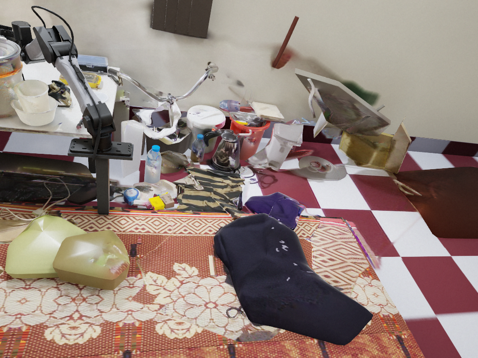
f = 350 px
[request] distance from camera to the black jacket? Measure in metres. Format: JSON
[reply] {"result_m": 1.38}
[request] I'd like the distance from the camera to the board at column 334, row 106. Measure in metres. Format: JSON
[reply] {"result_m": 1.82}
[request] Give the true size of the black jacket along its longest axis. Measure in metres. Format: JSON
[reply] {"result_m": 0.61}
